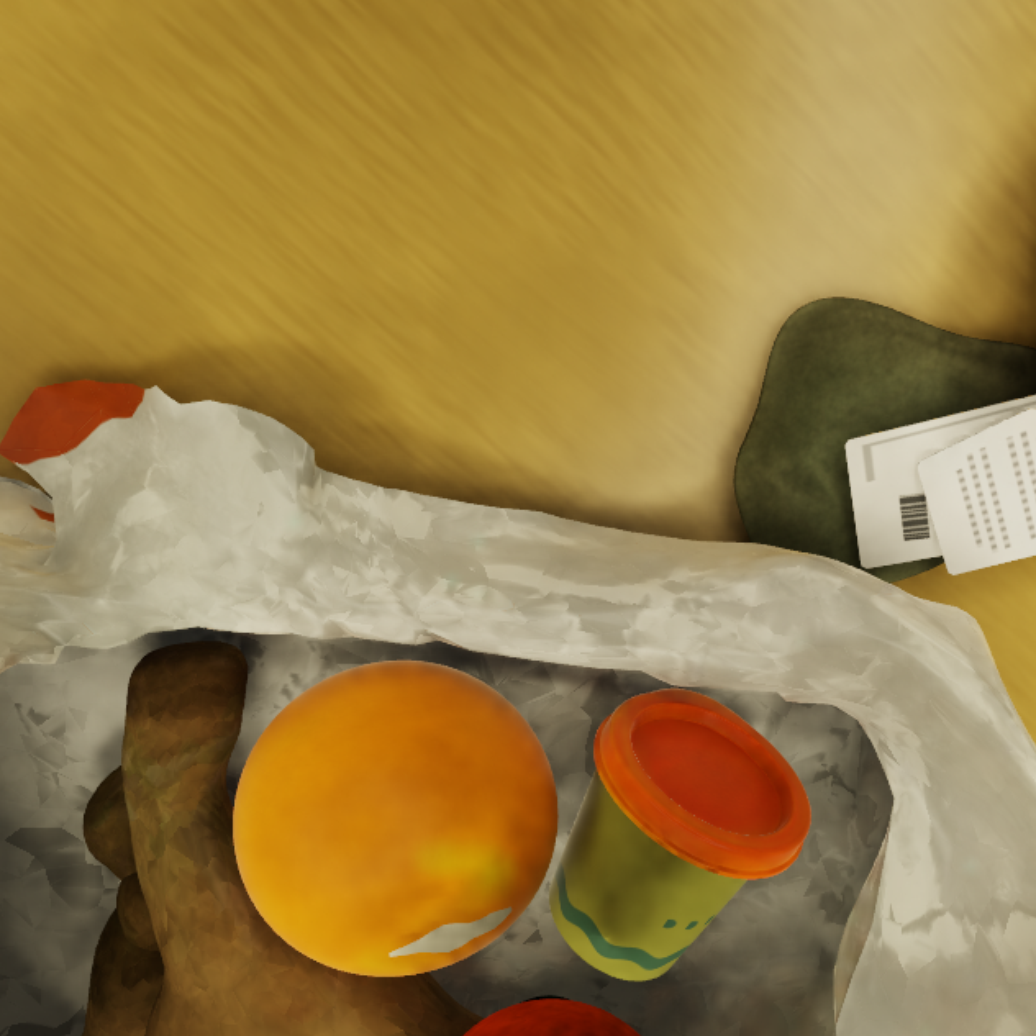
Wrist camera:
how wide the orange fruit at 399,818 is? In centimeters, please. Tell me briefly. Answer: For the orange fruit at 399,818, the width is 6.8 cm.
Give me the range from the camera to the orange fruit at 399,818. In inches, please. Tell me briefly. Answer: In this image, the depth of the orange fruit at 399,818 is roughly 6.8 in.
